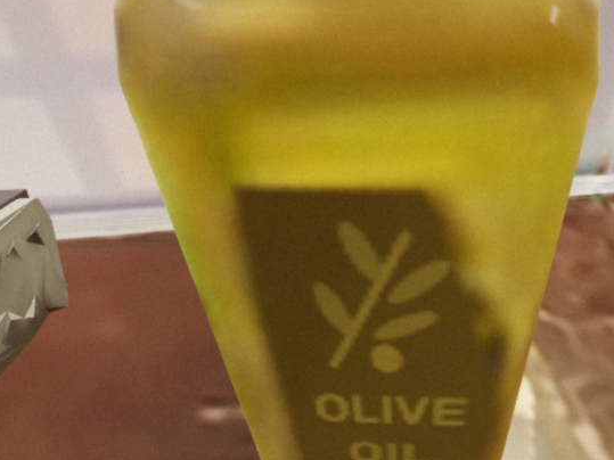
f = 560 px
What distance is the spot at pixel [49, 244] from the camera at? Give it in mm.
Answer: 75 mm
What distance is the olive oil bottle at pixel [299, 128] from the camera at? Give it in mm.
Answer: 46 mm
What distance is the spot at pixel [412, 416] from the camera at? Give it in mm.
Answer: 76 mm
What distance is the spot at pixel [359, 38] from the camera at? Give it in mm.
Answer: 40 mm
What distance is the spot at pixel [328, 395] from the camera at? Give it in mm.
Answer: 75 mm
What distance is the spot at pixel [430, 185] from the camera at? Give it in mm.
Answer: 47 mm
